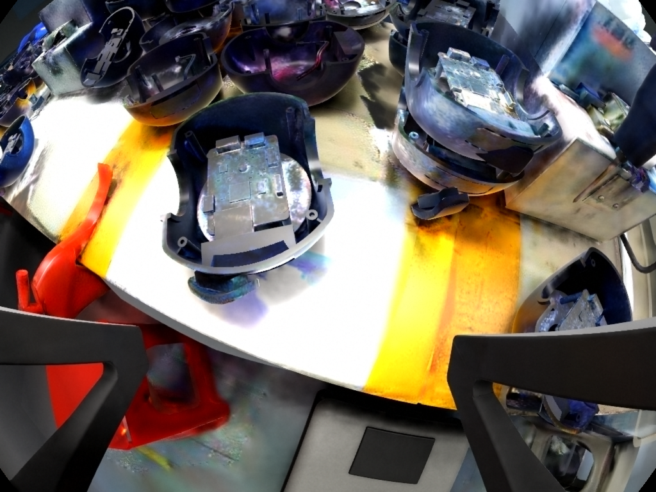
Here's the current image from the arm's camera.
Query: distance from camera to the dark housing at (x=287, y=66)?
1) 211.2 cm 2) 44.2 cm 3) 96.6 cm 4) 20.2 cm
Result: 4) 20.2 cm
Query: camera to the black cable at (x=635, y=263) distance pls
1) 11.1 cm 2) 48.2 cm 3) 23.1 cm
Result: 1) 11.1 cm
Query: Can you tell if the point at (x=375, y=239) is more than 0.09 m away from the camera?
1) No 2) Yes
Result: 2) Yes
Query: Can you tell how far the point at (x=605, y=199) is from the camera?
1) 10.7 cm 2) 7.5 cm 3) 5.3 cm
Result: 1) 10.7 cm
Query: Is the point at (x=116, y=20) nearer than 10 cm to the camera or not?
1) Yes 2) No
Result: 2) No
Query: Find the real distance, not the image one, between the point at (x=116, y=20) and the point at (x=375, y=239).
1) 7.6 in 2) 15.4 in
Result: 2) 15.4 in
